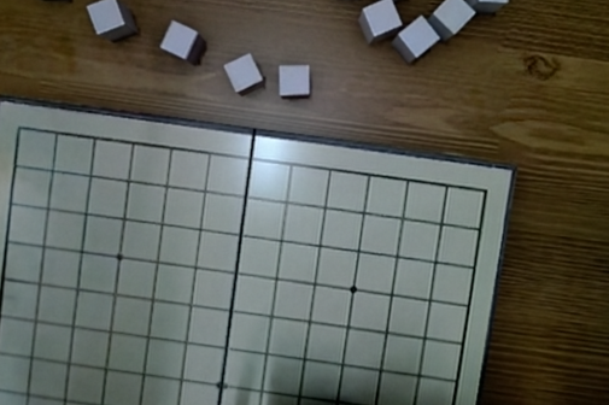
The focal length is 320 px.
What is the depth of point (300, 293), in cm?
11.5
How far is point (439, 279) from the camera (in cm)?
11.4
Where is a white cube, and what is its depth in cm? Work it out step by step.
Position in the image: (291, 81)
Endpoints: (294, 65), (294, 98)
Span in the image = 98 - 65 = 33 px
Real span ~ 1.2 cm
Distance = focal length * real span / span in the image = 320 * 1.2 / 33 = 11.6 cm
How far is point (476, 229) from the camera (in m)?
0.113
